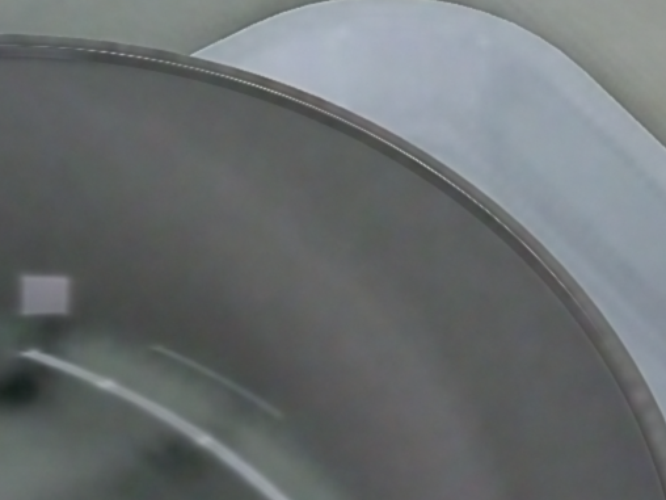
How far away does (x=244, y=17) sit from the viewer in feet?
1.265

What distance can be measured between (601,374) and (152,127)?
0.059 meters

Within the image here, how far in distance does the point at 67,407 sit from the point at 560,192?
0.285 ft

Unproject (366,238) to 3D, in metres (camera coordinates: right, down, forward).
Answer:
(0.004, -0.001, 0.280)

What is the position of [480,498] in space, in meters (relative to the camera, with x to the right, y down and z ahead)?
(0.016, 0.026, 0.279)

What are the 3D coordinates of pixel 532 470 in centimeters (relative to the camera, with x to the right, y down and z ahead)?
(2.1, 2.3, 27.2)

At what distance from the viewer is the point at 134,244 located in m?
0.293

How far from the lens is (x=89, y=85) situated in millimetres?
281

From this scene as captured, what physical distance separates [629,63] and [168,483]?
11.6 cm

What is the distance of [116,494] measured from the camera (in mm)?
298

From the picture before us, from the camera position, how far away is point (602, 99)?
358mm

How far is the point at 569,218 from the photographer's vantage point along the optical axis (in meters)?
0.354

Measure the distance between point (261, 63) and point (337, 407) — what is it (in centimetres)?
8.4

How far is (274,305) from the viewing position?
0.954 ft

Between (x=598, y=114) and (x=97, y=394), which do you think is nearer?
(x=97, y=394)

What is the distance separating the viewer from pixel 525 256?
262 millimetres

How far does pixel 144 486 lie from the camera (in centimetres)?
29.8
